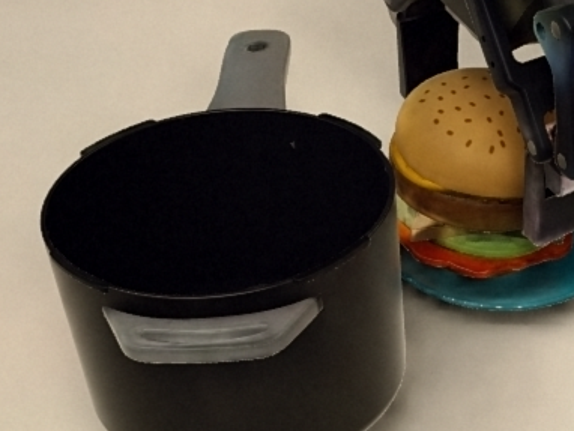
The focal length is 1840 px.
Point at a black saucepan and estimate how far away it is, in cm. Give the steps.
Location: (265, 368)
Endpoints: (64, 310), (396, 210)
Size in pixels = sqrt((396 - 64)**2 + (310 - 210)**2) = 347 px
Physical size ~ 10.8 cm
Depth = focal length * physical size / size in pixels = 1840 * 10.8 / 347 = 57.3 cm
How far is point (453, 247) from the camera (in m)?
0.671
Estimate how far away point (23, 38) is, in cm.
78.9
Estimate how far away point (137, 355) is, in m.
0.540
